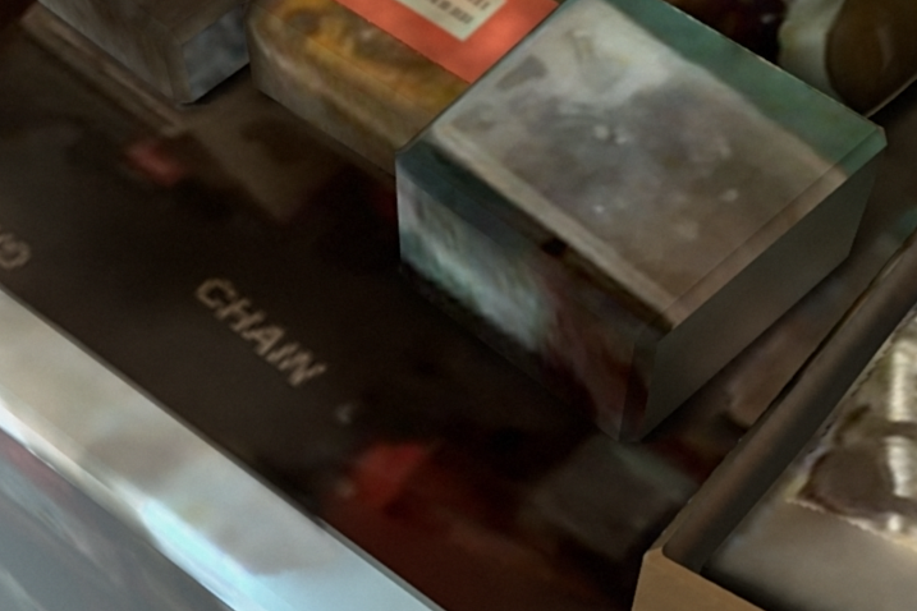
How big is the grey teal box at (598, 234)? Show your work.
Real size ≈ 10.7 cm
Edge pixels: (506, 358), (740, 45)
Apparent size = sqrt((740 - 506)^2 + (358 - 45)^2) = 391 px
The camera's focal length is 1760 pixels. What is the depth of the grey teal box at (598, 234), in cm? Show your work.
Distance = focal length * real size / apparent size = 1760 * 10.7 / 391 = 48.2 cm
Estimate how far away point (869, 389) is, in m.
0.43
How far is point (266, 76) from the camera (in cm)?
53.7
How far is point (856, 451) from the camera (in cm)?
42.5
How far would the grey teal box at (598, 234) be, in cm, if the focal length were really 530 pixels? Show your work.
Distance = focal length * real size / apparent size = 530 * 10.7 / 391 = 14.5 cm
